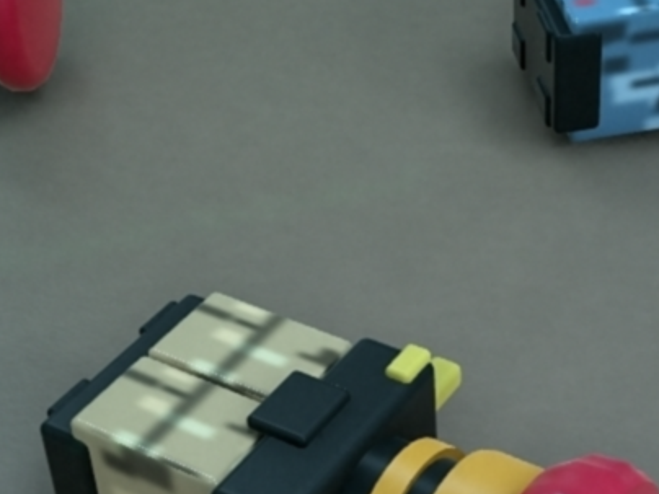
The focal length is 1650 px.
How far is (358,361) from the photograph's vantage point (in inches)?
9.30

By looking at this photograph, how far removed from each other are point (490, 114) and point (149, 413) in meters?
0.13

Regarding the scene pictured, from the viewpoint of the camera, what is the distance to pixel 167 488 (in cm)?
22.6

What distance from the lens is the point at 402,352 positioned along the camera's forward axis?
0.23m

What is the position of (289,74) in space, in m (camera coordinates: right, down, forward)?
(-0.009, -0.037, 0.353)

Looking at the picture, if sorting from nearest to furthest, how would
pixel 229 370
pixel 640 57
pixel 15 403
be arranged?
pixel 229 370
pixel 15 403
pixel 640 57

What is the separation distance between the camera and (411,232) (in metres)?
0.31

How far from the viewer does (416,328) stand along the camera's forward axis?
0.29 metres

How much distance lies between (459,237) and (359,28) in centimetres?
7.6

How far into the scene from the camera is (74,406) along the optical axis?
0.24m

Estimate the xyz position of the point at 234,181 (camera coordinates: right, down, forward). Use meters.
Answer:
(-0.019, -0.013, 0.323)

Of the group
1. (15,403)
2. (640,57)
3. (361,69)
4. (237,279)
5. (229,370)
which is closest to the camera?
(229,370)

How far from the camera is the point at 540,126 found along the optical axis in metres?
0.34

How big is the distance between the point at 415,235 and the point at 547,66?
0.05m

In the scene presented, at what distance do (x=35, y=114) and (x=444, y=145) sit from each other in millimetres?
85

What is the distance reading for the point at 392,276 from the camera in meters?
0.30

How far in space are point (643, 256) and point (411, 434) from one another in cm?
8.7

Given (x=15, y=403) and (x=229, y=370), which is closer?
(x=229, y=370)

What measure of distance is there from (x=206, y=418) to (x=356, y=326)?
0.07 m

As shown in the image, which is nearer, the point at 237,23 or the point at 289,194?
the point at 289,194

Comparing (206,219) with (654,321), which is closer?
(654,321)

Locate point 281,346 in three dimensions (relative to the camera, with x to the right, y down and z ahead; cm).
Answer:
(-0.7, 1.5, 24.1)

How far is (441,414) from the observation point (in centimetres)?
27.3
